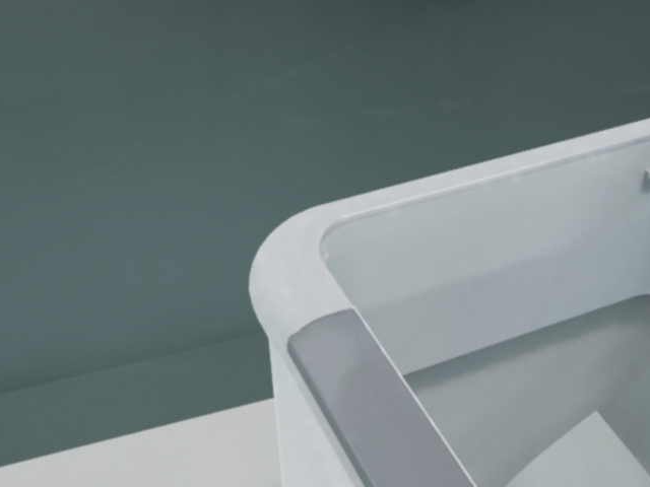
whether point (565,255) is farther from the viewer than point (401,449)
yes
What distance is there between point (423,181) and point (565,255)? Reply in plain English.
They're about 9.1 centimeters apart.
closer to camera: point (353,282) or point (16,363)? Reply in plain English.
Point (353,282) is the nearer one.
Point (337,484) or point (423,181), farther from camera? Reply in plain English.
Point (423,181) is farther.
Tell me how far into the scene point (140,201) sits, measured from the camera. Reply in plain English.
Somewhere near 205.4 centimeters.
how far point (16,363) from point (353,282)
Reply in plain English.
Around 147.7 centimeters.
